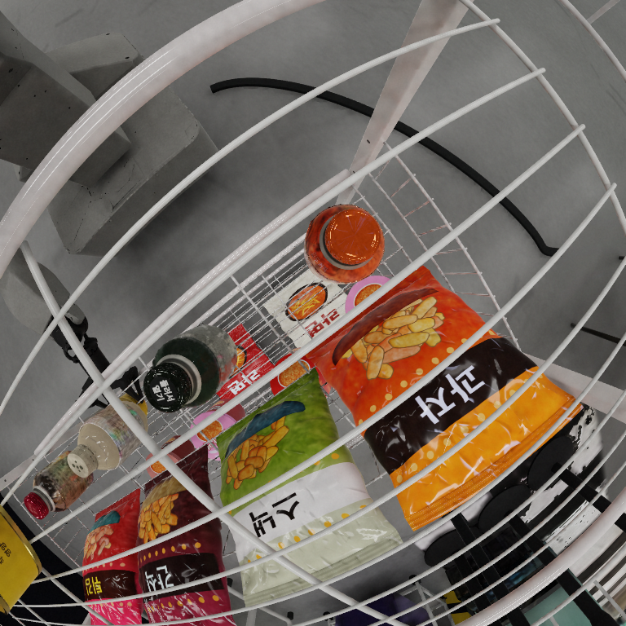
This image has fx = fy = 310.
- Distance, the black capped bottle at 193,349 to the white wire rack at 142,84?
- 21.5 cm
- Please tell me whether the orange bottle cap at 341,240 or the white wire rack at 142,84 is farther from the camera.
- the orange bottle cap
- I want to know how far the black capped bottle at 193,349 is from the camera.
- 24.1 cm
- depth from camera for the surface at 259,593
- 18.5 cm
